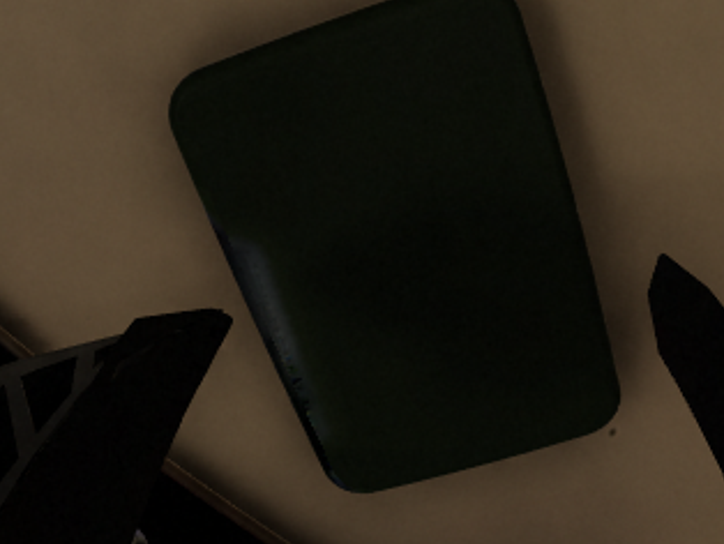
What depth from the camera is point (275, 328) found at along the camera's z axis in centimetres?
14.8

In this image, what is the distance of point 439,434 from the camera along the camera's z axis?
0.511 feet

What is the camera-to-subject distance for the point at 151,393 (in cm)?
10.5

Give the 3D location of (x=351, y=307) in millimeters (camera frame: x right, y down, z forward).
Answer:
(-2, 7, 145)

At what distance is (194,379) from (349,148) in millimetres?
48

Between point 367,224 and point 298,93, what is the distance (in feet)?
0.088

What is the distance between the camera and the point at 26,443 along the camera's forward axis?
0.076m

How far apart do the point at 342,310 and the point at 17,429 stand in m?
0.076

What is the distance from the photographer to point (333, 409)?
0.154m

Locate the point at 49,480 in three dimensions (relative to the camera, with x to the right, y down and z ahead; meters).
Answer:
(-0.034, 0.023, 0.076)

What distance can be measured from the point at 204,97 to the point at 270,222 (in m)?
0.026

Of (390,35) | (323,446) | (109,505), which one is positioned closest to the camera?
(109,505)

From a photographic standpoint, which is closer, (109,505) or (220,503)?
(109,505)

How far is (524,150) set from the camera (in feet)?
0.429

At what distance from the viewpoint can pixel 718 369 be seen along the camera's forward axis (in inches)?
3.93

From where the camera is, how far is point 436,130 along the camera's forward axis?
13.0 centimetres
